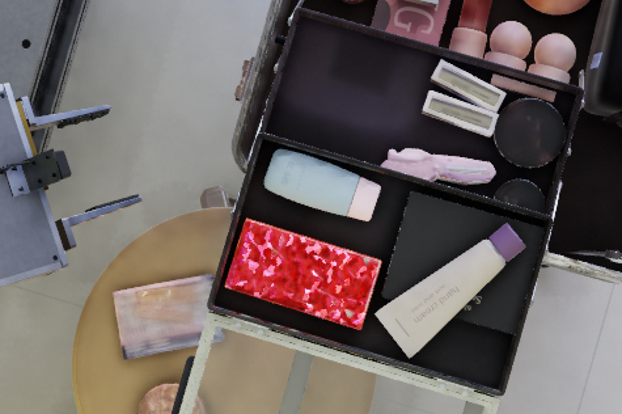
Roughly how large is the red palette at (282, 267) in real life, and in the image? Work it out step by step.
True span: about 12.2 cm
Opposite edges: (234, 252), (371, 295)
Apparent span = sqrt((371 - 234)^2 + (295 - 252)^2) = 144 px
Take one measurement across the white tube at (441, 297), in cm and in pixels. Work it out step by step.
True span: about 11.5 cm
Opposite edges: (391, 336), (498, 253)
Apparent span = sqrt((498 - 391)^2 + (336 - 253)^2) = 135 px
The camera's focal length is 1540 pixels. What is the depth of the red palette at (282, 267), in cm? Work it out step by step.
Distance from the camera = focal length * true span / apparent span = 1540 * 12.2 / 144 = 130.5 cm
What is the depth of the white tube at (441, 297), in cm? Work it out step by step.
Distance from the camera = focal length * true span / apparent span = 1540 * 11.5 / 135 = 131.2 cm
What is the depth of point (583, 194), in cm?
145.2
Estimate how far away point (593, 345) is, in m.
1.964
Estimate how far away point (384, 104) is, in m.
1.367
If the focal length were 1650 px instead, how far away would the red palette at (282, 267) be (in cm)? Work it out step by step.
Distance from the camera = focal length * true span / apparent span = 1650 * 12.2 / 144 = 139.8 cm
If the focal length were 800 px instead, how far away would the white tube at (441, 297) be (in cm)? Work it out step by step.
Distance from the camera = focal length * true span / apparent span = 800 * 11.5 / 135 = 68.1 cm
